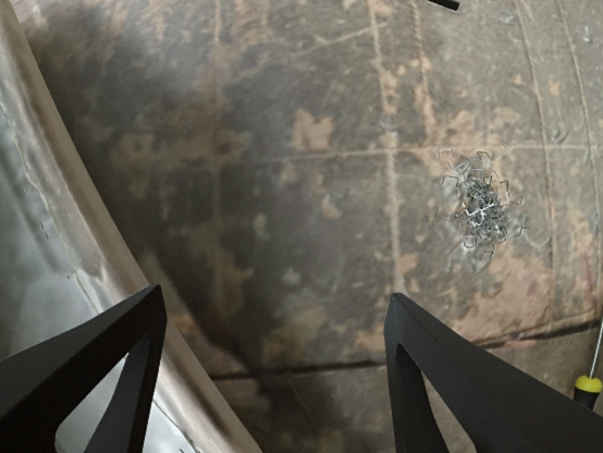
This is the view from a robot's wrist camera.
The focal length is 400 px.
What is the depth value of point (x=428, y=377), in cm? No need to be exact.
It's about 8 cm away.
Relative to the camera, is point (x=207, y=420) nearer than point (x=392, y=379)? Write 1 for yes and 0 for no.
0
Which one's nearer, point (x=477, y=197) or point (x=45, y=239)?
I'd say point (x=45, y=239).
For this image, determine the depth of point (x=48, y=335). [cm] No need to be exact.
Around 19 cm.
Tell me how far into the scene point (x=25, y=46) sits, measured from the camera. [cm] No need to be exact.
22 cm from the camera.
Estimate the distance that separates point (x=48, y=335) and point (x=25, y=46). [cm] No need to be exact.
Roughly 20 cm in a straight line.
